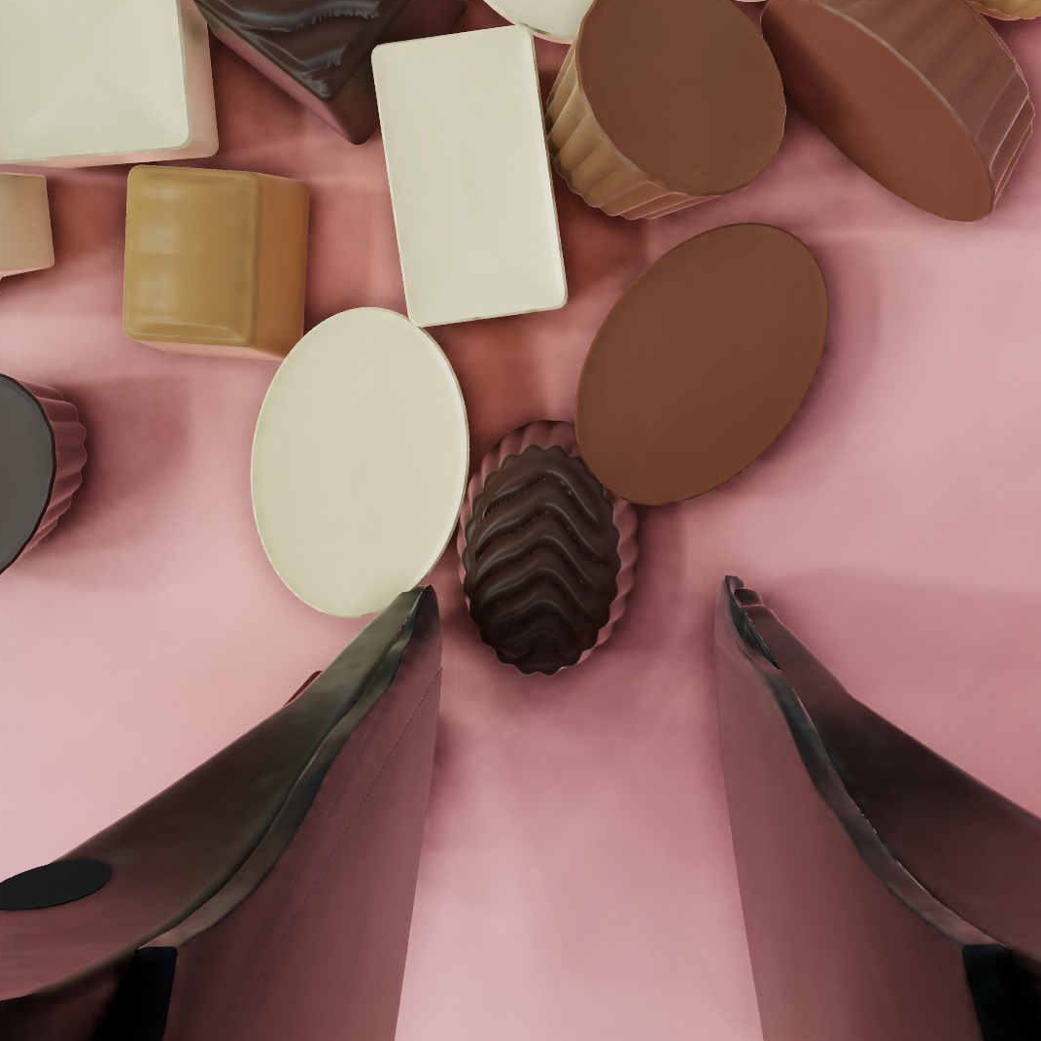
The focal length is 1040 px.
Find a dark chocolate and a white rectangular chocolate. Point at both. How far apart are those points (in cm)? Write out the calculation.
Dark chocolate: pixel (525, 508), depth ~ 13.7 cm
White rectangular chocolate: pixel (467, 93), depth ~ 13.4 cm
Offset in the image plane ~ 5.4 cm
Depth offset = 13.7 - 13.4 = 0.3 cm
Total distance = sqrt(offset in the image plane**2 + depth offset**2) = sqrt(5.4**2 + 0.3**2) = 5.4 cm
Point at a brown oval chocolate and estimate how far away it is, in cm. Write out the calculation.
Position in the image: (942, 152)
Edge pixels: (837, 148), (976, 9)
Size in the image = sqrt((976 - 837)**2 + (148 - 9)**2) = 197 px
True size ~ 2.6 cm
Distance from the camera = focal length * true size / size in the image = 1040 * 2.6 / 197 = 13.7 cm
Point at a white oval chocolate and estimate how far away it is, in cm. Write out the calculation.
Position in the image: (382, 468)
Edge pixels: (360, 308), (360, 616)
Size in the image = 616 - 308 = 308 px
True size ~ 4.1 cm
Distance from the camera = focal length * true size / size in the image = 1040 * 4.1 / 308 = 13.8 cm
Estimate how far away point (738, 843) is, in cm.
12.8
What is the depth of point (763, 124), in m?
0.13
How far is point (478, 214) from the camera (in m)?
0.14
